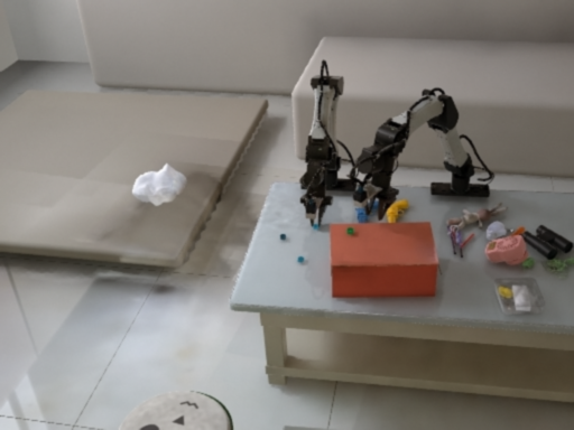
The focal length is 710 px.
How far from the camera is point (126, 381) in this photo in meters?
2.41

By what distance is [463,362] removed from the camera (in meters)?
2.28

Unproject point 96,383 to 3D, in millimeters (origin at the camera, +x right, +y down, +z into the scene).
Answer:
(-643, 571, 2413)

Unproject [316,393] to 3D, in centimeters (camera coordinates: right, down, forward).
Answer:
(9.7, 58.1, 232.0)

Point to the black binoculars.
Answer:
(544, 235)

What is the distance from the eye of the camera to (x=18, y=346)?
2588mm

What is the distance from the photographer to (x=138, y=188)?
2.57 metres

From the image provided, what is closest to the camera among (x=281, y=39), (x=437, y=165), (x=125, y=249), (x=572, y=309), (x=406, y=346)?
(x=572, y=309)

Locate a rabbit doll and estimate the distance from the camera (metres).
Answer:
[466,220], 2.336 metres

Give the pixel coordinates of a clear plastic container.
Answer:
(507,310)

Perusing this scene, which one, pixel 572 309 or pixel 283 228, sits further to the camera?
pixel 283 228

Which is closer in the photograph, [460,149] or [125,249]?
[460,149]

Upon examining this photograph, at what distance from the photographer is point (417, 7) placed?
12.427 feet

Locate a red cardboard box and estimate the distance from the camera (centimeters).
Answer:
[410,269], 201.0 centimeters

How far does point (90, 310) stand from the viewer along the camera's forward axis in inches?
107.61

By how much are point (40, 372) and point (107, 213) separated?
0.82 meters

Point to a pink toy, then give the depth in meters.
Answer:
(510,246), 2.111 meters

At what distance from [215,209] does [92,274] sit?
23.81 inches

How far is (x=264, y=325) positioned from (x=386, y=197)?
54.8 cm

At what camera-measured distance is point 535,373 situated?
7.283 ft

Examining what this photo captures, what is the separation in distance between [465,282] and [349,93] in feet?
4.88

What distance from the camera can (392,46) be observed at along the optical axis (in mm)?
3806
